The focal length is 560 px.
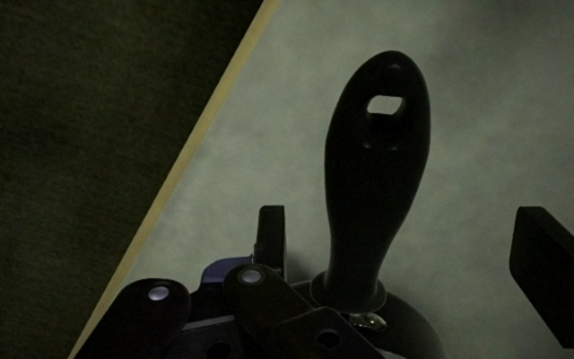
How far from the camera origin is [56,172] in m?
0.841

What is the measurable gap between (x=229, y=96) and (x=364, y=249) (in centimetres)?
11.9

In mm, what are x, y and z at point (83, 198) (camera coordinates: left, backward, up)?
(311, -857, -29)

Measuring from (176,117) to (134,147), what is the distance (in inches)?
3.23

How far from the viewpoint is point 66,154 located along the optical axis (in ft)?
2.711

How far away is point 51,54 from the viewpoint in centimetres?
76.1

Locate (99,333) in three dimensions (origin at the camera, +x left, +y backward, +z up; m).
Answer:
(0.033, -0.098, -0.027)

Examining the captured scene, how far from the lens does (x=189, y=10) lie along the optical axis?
72.2cm

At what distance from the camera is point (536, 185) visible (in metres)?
0.306

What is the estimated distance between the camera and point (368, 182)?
0.642ft

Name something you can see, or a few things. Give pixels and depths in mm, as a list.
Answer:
- small black saucepan (366, 143): 186 mm

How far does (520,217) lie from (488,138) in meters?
0.149

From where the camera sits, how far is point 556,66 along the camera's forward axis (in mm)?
277

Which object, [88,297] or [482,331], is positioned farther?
[88,297]

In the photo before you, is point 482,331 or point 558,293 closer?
point 558,293

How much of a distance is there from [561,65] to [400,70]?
0.152 meters

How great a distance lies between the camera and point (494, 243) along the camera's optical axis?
0.323m

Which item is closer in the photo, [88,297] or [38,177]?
[38,177]
